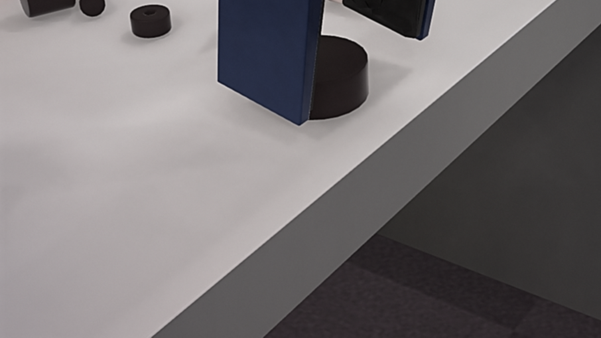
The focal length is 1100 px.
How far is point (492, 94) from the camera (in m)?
0.321
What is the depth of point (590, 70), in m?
1.122
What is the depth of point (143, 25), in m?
0.325
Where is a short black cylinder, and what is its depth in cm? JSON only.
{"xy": [154, 24], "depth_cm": 32.5}
